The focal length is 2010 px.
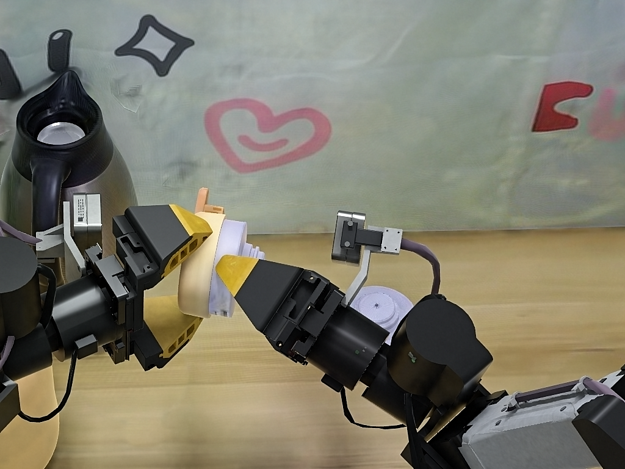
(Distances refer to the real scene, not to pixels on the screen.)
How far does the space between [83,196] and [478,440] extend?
383 mm

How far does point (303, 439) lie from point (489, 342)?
0.708ft

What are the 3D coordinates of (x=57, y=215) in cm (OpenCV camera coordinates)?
(-22.1, -1.6, 173.8)

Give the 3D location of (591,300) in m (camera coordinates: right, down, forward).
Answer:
(0.277, 0.065, 1.993)

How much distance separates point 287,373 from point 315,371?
2.7cm

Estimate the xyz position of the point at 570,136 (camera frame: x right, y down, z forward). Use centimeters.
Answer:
(25.1, -9.5, 195.3)

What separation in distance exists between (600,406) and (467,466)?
19.9 centimetres

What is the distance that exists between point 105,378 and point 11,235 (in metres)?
0.29

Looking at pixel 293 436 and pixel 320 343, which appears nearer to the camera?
pixel 320 343

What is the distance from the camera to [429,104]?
187.6 cm

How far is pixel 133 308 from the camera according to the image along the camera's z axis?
1584 millimetres

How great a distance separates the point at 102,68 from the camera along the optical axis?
181.6 centimetres

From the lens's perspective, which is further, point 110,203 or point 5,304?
point 110,203

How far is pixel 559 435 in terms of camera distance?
1.47m

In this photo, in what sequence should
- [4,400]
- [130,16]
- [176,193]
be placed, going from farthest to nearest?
[176,193] → [130,16] → [4,400]

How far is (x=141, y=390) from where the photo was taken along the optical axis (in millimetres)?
1908

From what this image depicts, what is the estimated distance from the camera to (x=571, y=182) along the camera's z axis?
2.00 metres

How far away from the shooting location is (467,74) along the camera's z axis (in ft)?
6.03

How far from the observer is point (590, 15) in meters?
1.81

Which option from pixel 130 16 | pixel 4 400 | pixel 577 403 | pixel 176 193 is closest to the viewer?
pixel 577 403

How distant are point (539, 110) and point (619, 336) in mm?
242

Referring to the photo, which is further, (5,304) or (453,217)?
(453,217)

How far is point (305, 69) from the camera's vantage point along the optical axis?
1.82 m
